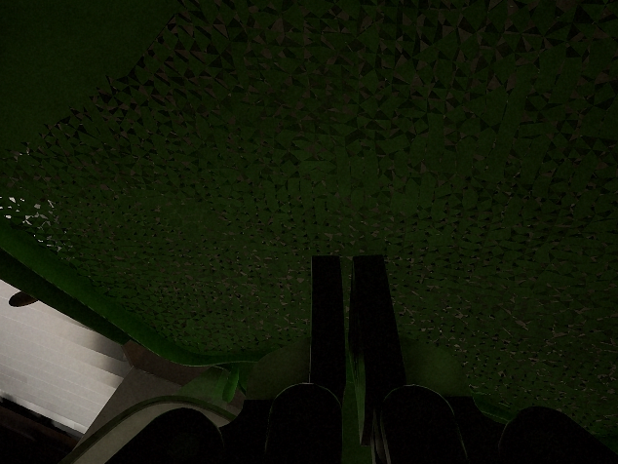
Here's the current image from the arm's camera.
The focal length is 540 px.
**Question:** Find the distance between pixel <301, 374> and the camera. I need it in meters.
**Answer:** Relative to the camera, pixel <301, 374> sits at a depth of 0.100 m.

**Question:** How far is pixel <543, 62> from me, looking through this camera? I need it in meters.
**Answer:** Looking through the camera, pixel <543, 62> is about 0.087 m away.

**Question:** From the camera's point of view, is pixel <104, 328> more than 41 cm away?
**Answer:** No

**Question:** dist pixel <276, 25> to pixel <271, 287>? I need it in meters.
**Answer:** The Euclidean distance from pixel <276, 25> to pixel <271, 287> measures 0.108 m.

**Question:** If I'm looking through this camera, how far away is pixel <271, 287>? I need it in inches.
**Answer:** Looking through the camera, pixel <271, 287> is about 7.0 in away.

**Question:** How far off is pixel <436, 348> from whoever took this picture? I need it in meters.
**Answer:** Pixel <436, 348> is at a depth of 0.106 m.

